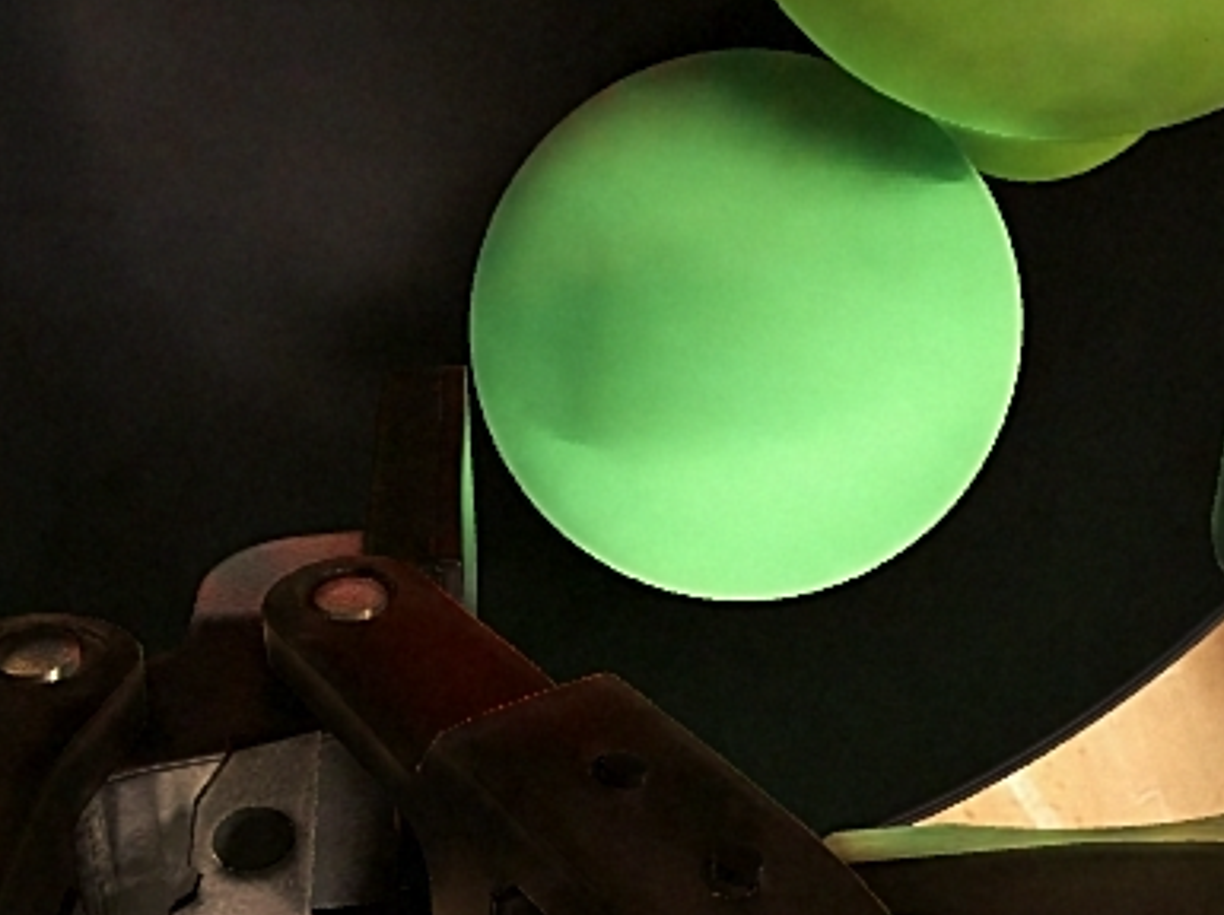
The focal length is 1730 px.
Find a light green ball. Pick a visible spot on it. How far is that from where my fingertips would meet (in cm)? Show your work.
Where the fingertips would meet: pixel (827, 429), depth ≈ 16.5 cm
Light green ball: pixel (729, 351), depth ≈ 16.5 cm
Forward = object depth - fingertip depth = 16.5 - 16.5 = 0.0 cm
Right of the fingertips ≈ -0.9 cm
Down from the fingertips ≈ -0.7 cm
Total distance = sqrt(forward^2 + right^2 + down^2) = sqrt(0.0^2 + (-0.9)^2 + (-0.7)^2) = 1.1 cm
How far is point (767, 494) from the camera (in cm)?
17.0
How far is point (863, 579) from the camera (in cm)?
21.6
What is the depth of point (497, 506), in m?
0.219
